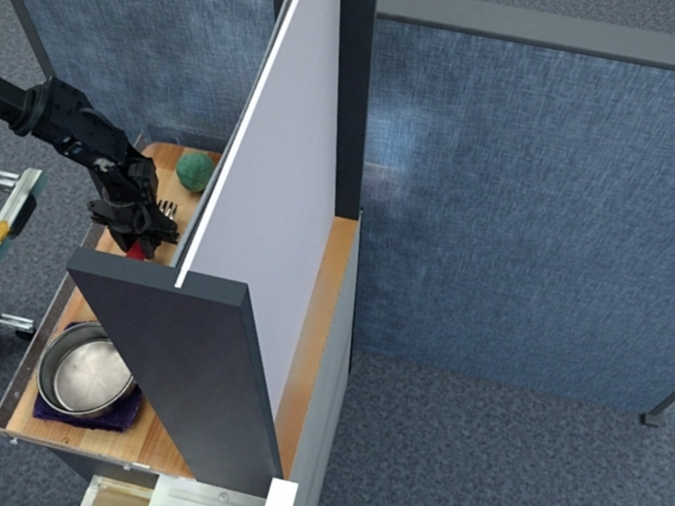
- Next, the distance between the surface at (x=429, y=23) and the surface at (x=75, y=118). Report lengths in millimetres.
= 350
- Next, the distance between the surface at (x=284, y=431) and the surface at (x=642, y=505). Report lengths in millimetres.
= 865
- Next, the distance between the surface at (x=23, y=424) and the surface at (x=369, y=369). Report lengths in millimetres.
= 780
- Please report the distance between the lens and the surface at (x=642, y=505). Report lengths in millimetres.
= 1254
